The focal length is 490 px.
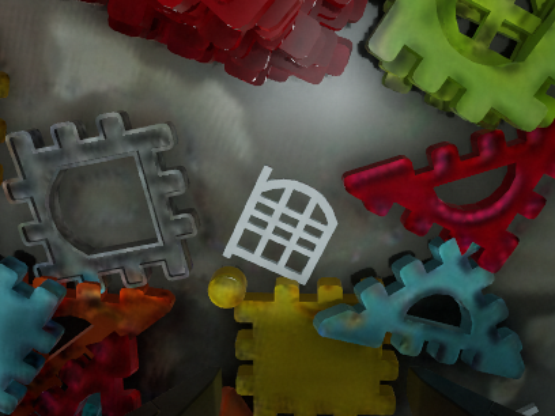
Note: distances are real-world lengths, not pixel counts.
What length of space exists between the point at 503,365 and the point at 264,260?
86 millimetres

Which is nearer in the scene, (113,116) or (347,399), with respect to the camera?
(113,116)

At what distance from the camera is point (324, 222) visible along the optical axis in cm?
15.6

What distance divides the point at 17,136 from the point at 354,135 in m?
0.100

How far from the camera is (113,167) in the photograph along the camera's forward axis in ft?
0.504

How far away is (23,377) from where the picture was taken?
161 millimetres

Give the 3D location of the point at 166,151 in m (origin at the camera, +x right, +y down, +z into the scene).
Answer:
(-0.034, -0.017, 0.152)

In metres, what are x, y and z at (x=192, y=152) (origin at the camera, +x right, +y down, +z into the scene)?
(-0.026, -0.017, 0.152)

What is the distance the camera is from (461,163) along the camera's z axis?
0.143m

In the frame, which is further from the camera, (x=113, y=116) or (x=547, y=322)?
(x=547, y=322)

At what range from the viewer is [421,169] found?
0.148 metres

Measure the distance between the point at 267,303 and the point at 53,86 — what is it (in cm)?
9.3

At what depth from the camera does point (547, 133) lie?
0.139m

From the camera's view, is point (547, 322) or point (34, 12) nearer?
point (34, 12)

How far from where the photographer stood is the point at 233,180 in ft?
0.503

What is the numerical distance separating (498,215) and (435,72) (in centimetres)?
5.0

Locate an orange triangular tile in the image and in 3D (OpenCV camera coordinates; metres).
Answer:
(117, 314), at (-0.052, 0.035, 0.160)

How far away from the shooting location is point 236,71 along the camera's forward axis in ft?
0.373

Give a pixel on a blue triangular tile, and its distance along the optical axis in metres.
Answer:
[465, 286], 0.153 metres
